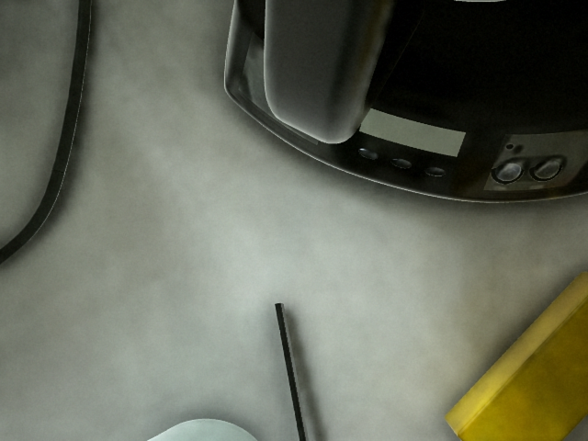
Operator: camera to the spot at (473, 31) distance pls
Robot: around 20.9 cm
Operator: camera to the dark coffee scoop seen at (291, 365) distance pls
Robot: around 23.3 cm
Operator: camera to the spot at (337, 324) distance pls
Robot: around 24.4 cm
